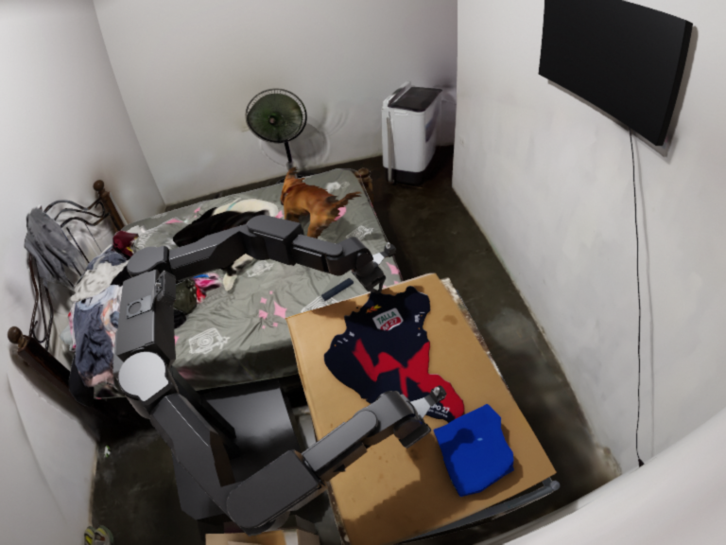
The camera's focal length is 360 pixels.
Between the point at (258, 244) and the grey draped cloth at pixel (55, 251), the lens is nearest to the point at (258, 244).
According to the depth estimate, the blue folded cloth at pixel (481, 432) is 2.5 ft from the camera.
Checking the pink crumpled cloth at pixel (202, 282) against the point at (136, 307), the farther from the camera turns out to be the pink crumpled cloth at pixel (202, 282).
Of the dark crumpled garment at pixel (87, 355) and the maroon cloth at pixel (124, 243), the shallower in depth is the dark crumpled garment.
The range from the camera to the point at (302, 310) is 5.3 ft.
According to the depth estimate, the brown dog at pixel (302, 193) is 5.9 ft from the camera.
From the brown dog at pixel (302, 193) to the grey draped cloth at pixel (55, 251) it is 4.6 ft.
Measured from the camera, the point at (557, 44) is 3.8 ft away.
